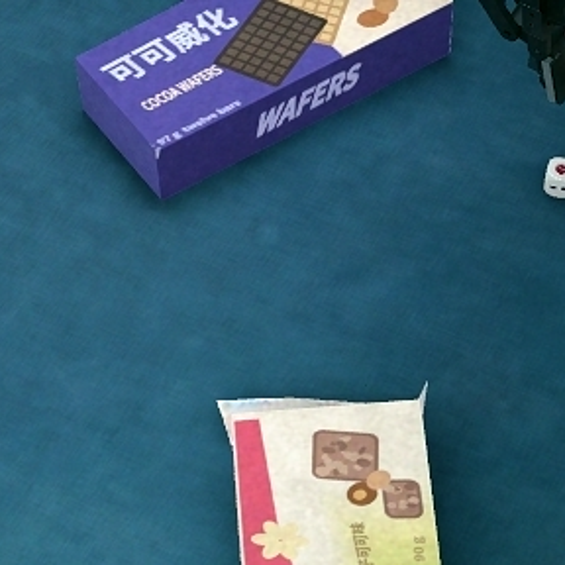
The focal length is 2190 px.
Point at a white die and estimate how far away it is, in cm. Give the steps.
Position in the image: (556, 175)
Endpoints: (557, 196), (564, 158)
Span in the image = sqrt((564 - 557)^2 + (196 - 158)^2) = 39 px
Real span: about 2.3 cm
Depth = focal length * real span / span in the image = 2190 * 2.3 / 39 = 129.2 cm
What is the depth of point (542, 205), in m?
1.309
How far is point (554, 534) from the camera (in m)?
1.174
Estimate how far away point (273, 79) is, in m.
1.321
